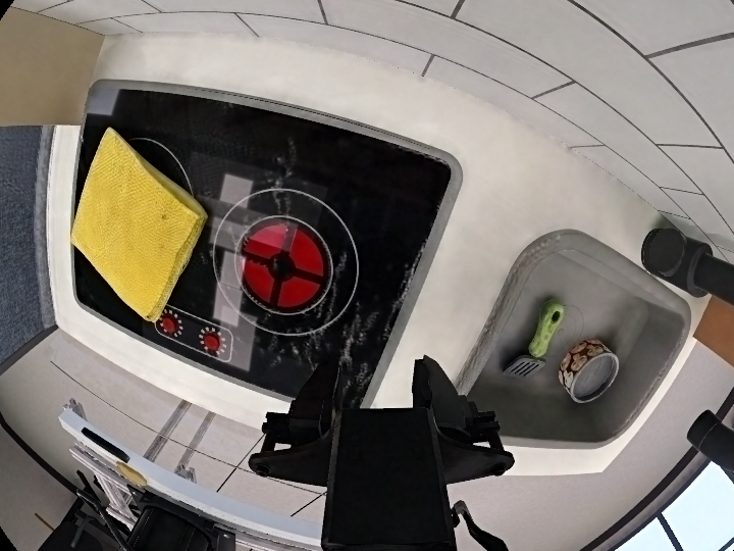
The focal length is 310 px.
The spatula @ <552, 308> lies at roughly 0.241 meters from the camera.
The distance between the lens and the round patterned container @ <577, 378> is 0.259 meters.
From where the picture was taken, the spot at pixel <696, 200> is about 0.097 meters away.
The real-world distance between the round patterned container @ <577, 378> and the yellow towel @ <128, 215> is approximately 0.409 meters.
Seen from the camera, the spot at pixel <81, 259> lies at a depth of 0.182 meters.
